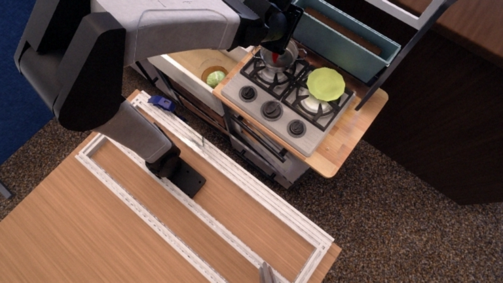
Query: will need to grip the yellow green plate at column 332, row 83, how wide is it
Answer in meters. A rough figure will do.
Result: 0.09 m
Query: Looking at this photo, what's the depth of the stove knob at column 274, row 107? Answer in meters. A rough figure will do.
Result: 0.64 m
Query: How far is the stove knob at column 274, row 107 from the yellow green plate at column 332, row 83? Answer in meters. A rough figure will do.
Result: 0.16 m
